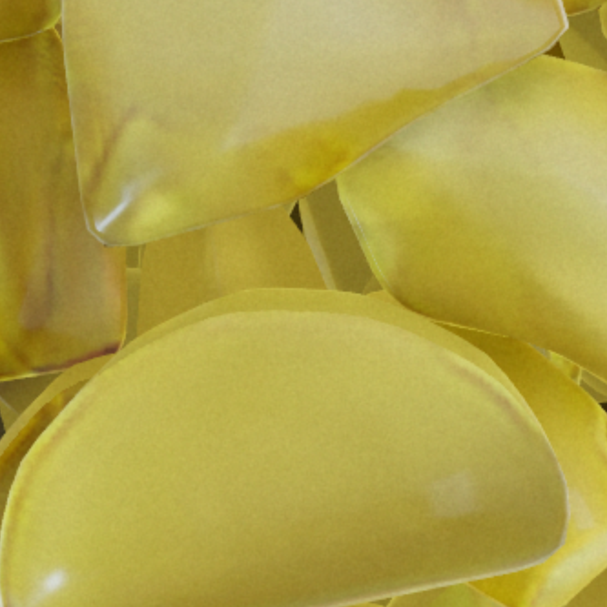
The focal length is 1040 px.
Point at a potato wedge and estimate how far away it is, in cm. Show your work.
Pixel: (325, 438)
Endpoints: (5, 510), (524, 400)
Size in the image = sqrt((524 - 5)^2 + (510 - 400)^2) = 531 px
Physical size ≈ 4.8 cm
Distance = focal length * physical size / size in the image = 1040 * 4.8 / 531 = 9.4 cm
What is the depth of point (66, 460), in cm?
9.1
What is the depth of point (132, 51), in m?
0.096
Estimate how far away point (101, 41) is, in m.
0.097
